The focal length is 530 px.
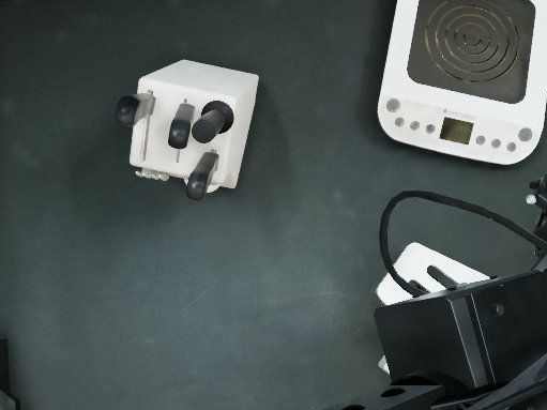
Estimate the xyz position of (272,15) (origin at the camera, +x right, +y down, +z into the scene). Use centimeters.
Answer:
(-0.1, -19.1, 53.2)

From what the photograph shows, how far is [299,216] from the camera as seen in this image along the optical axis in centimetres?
49.1

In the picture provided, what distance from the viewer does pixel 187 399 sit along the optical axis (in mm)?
454

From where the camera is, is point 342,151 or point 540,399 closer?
point 540,399

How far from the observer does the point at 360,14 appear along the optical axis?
0.537 m

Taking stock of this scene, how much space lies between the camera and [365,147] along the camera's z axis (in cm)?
50.8

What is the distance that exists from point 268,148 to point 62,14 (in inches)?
9.66

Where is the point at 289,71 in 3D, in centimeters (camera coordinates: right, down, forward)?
(1.6, -13.2, 52.1)

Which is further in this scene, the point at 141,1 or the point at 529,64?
the point at 141,1

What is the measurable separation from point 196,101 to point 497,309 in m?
0.271

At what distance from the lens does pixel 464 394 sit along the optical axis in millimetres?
141

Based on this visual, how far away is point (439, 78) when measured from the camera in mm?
488

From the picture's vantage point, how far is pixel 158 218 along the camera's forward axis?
19.10 inches

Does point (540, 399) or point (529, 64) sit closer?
point (540, 399)

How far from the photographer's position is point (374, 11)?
0.538m

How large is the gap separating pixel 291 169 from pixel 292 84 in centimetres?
8.7

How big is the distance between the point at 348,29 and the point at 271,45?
0.263 ft
